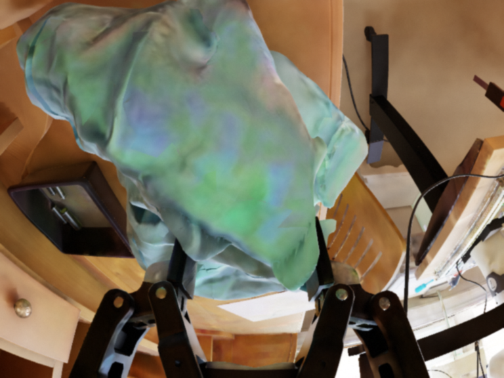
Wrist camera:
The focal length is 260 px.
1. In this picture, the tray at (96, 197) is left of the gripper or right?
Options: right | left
left
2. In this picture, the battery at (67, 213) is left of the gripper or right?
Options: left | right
left
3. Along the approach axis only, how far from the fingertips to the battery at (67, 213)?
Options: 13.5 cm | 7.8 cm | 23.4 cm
13.5 cm
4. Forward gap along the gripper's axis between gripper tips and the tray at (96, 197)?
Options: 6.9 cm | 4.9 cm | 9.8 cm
9.8 cm
